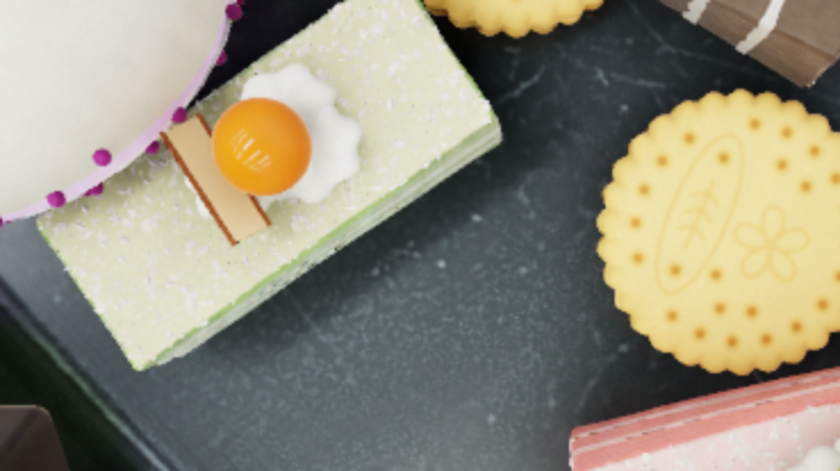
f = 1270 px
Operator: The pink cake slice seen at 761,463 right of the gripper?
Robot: Yes
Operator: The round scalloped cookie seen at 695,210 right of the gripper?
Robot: Yes
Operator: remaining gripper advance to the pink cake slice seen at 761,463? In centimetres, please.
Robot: 6.4cm
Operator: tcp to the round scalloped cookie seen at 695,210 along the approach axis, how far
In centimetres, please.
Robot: 10.2cm
